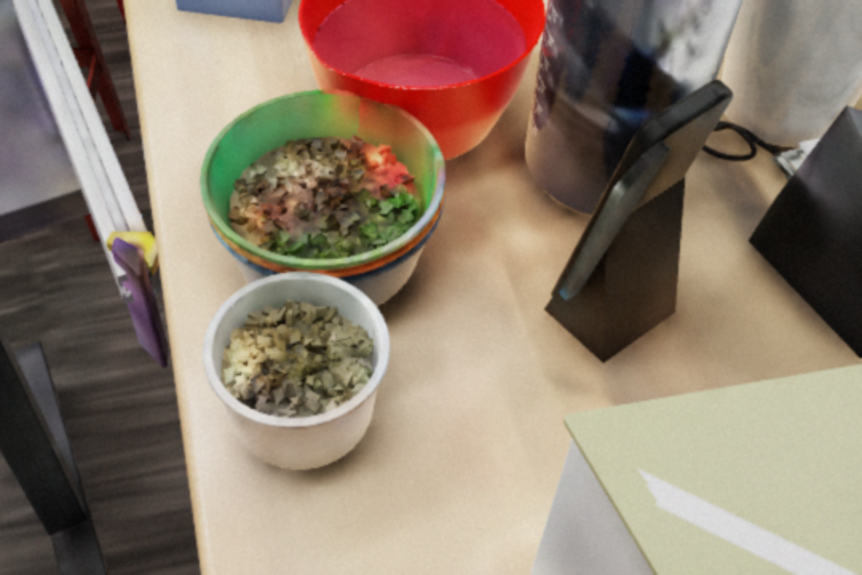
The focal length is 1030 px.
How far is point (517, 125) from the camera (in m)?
0.64
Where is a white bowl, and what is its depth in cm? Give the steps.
Position in the image: (270, 440)
Edges: (261, 458), (320, 275)
Apparent size = √((320 − 261)² + (458 − 275)²) = 192 px
True size ≈ 9.0 cm
Depth = focal length × true size ÷ apparent size = 1030 × 9.0 ÷ 192 = 48.3 cm
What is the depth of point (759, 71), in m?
0.59
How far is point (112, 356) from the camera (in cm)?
179.2
